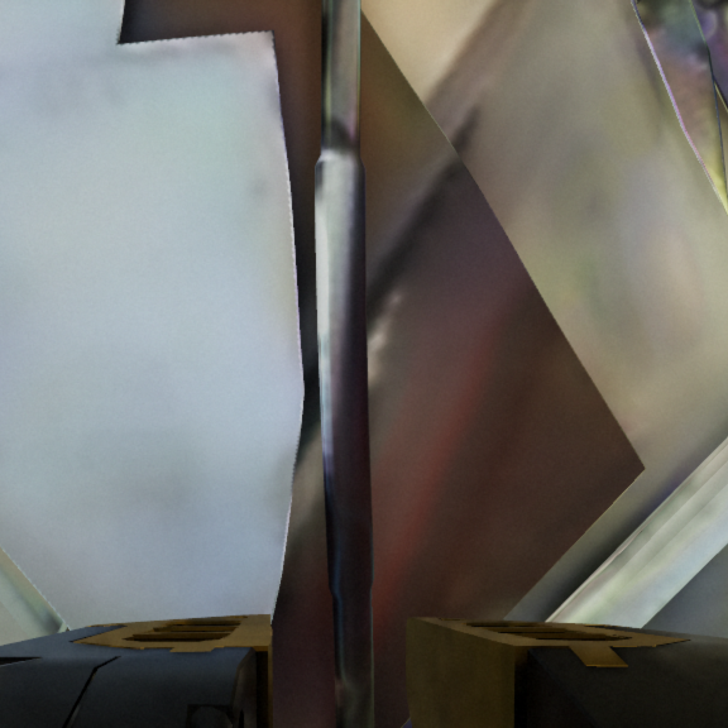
wrist cam up-down from the gripper's centerline to the metal thread snips (cm; use signs: + is down)	-11.5
jaw tips to the metal thread snips forward along the approach axis (cm)	1.7
gripper advance to level with the white paper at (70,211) (cm)	1.3
up-down alignment to the white paper, tool frame (cm; count down as positive)	-8.3
distance camera to the spot at (139,225) (cm)	12.9
